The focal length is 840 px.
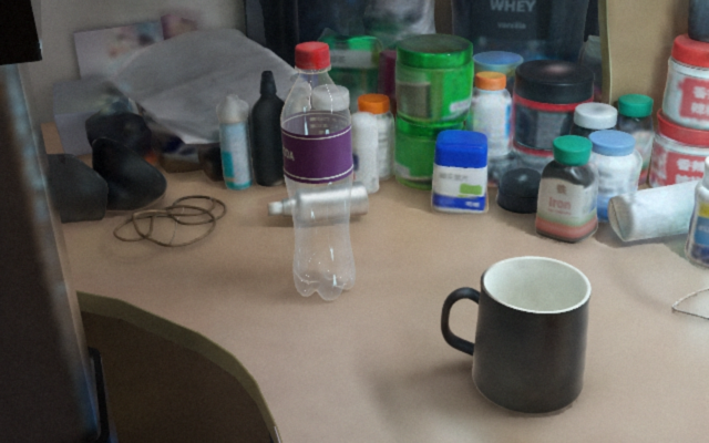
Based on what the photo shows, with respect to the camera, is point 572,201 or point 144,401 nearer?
point 572,201

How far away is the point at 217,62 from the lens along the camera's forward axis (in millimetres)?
1232

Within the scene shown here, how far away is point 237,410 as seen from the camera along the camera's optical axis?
1705 millimetres

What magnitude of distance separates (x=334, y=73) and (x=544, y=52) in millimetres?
297

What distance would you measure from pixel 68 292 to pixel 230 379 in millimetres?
1088

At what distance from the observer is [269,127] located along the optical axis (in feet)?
3.475

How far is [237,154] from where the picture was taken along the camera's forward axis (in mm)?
1068

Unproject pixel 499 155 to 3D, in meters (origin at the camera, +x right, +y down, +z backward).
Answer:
(0.186, -0.085, -1.085)

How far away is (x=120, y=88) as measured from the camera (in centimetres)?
118.9

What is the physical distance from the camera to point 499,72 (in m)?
1.113

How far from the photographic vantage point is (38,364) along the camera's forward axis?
0.605 m

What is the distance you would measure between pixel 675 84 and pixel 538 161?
184 mm

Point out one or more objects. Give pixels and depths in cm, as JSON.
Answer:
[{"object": "white bottle", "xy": [674, 199], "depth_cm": 92.4}, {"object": "green jar", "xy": [441, 73], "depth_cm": 99.8}, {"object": "clear bottle", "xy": [310, 164], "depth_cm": 77.8}, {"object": "supplement bottle", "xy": [565, 220], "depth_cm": 93.1}]

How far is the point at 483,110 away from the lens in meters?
1.063

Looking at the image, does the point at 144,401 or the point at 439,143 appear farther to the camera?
the point at 144,401

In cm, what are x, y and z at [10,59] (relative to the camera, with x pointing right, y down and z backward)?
(-17.8, -8.4, -43.7)

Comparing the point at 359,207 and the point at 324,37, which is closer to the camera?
the point at 359,207

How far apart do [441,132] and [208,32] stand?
478mm
